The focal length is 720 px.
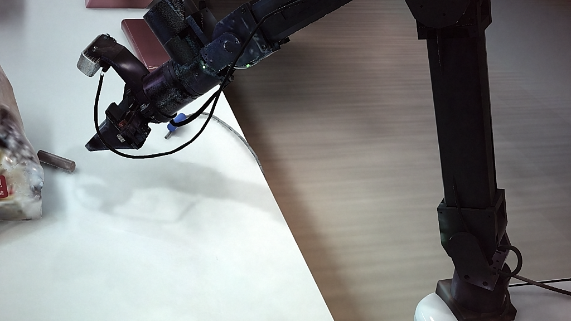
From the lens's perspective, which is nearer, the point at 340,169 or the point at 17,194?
the point at 17,194

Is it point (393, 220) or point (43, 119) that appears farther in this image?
point (393, 220)

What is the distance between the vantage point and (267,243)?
0.90m

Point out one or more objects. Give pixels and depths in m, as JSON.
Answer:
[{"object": "brown cylinder", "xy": [68, 165], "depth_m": 0.990}]

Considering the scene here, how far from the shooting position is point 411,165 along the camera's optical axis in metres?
2.67

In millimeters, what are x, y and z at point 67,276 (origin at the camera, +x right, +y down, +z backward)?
(-245, 130, -808)

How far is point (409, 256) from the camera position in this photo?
7.126 ft

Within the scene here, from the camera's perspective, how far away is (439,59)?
0.70 m

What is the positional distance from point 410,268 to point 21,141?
1453mm

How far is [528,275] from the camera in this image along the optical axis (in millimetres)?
2150

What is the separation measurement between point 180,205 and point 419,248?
4.557ft

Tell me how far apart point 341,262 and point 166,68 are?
1.35 m

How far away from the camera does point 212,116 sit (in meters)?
1.18

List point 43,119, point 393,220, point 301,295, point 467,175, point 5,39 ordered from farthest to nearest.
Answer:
1. point 393,220
2. point 5,39
3. point 43,119
4. point 301,295
5. point 467,175

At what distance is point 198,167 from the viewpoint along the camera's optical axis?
1045mm

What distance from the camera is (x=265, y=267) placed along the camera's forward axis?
858 mm

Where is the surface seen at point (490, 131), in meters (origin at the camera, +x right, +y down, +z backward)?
(0.212, -0.030, -0.743)

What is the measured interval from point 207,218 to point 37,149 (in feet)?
0.96
